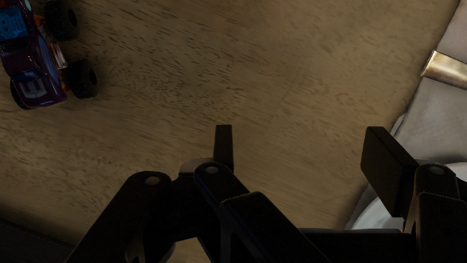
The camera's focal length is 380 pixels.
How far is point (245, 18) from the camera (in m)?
0.264
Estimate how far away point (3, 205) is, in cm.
31.8
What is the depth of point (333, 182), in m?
0.314
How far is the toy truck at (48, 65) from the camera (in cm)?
23.5
